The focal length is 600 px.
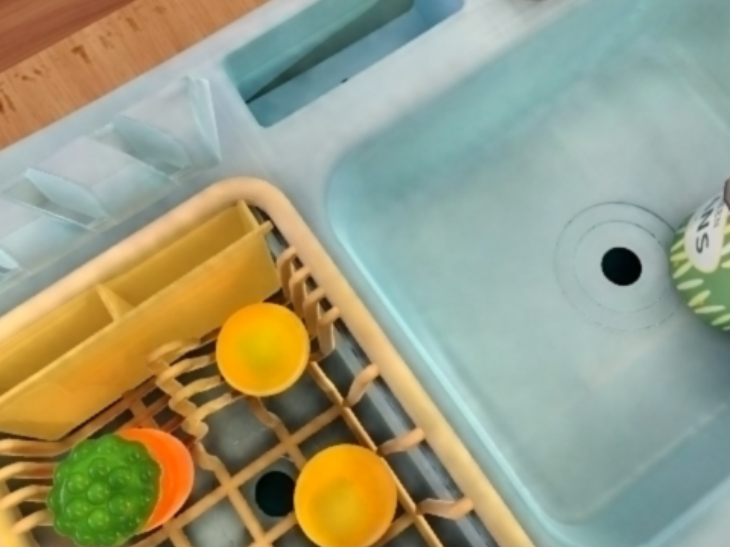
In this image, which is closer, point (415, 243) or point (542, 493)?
point (542, 493)

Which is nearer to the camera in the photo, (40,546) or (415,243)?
(40,546)

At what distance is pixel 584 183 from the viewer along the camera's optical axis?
0.892ft

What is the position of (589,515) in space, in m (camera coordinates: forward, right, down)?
(0.235, 0.090, 0.097)

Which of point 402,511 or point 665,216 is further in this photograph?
point 665,216

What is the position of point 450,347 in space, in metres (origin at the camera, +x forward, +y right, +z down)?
(0.254, 0.037, 0.031)

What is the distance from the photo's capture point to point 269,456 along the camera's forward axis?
0.776 feet

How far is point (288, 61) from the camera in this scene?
0.838 ft

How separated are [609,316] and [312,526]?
0.496 ft

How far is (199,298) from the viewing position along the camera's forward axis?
0.701ft

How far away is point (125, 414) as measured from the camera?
0.25m

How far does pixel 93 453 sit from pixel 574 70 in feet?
0.81

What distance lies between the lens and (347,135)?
220 mm

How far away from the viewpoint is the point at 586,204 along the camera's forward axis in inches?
10.61

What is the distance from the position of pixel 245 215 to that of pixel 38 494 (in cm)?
10.8

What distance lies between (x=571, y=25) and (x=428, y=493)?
0.20 meters

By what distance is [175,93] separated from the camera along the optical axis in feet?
0.66
